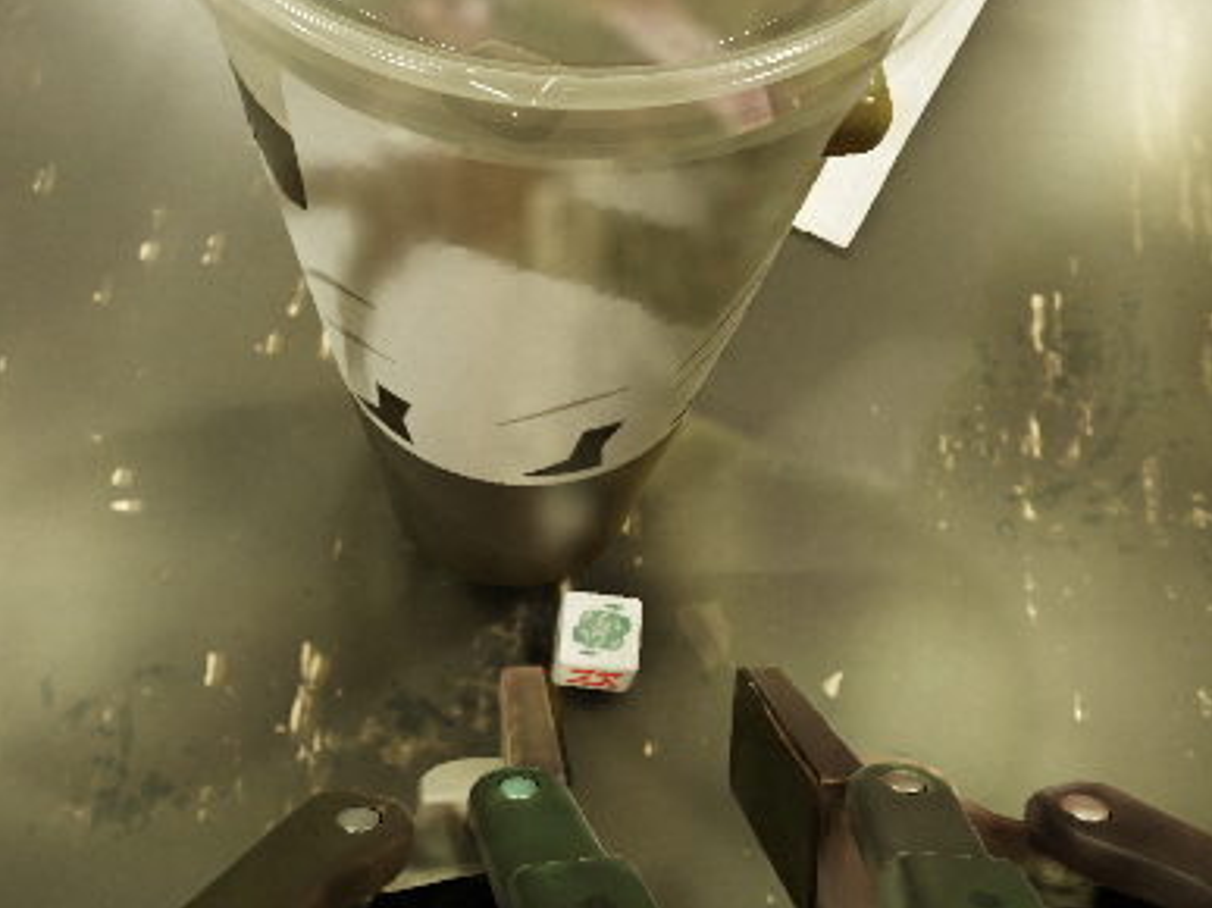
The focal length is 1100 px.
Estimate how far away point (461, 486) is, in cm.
19.0
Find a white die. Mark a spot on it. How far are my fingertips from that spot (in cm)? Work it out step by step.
Where the fingertips would meet: pixel (639, 723), depth: about 17.4 cm
White die: pixel (584, 637), depth: about 22.2 cm
Ahead = object depth - fingertip depth = 22.2 - 17.4 = 4.8 cm
Right of the fingertips: about -0.5 cm
Down from the fingertips: about -1.0 cm
Distance = sqrt(ahead^2 + right^2 + down^2) = sqrt(4.8^2 + (-0.5)^2 + (-1.0)^2) = 4.9 cm
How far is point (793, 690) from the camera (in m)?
0.160
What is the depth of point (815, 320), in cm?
27.4
